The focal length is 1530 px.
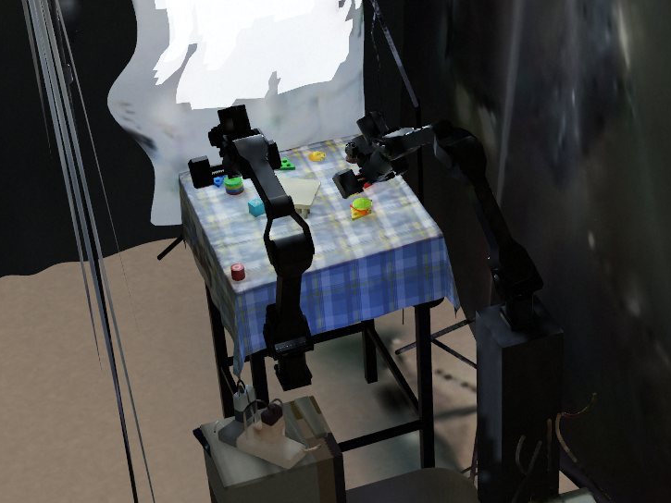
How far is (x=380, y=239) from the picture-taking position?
3.505 m

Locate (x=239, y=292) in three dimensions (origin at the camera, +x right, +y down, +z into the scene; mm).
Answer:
(-212, 91, 3378)

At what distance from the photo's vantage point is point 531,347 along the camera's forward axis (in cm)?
319.0

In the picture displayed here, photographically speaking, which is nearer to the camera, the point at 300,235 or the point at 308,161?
the point at 300,235

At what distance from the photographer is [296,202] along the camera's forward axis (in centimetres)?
356.7

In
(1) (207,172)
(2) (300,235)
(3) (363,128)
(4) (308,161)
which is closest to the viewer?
(2) (300,235)

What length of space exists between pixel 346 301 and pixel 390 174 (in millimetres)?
322

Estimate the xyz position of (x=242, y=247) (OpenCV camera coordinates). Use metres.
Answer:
(-0.214, -0.010, 3.514)

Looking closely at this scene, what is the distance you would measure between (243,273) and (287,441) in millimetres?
412

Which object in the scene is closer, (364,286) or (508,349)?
(508,349)

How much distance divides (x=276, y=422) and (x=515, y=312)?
21.60 inches

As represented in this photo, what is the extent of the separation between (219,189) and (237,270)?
1.273 feet

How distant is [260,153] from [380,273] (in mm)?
646

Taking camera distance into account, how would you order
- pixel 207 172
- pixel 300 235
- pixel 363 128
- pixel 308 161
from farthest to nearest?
pixel 308 161
pixel 363 128
pixel 207 172
pixel 300 235

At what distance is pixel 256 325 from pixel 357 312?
24.6 cm

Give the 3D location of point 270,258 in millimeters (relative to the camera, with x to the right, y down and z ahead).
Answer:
(-120, 13, 2841)

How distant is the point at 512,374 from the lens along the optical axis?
321.5 cm

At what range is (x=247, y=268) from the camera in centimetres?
344.5

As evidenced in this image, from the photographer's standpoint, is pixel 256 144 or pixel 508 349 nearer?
pixel 256 144

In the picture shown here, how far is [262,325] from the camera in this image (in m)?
3.447

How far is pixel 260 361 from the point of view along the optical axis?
3.553 meters

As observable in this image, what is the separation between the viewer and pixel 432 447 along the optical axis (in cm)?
390.0

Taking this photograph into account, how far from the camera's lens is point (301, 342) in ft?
10.051
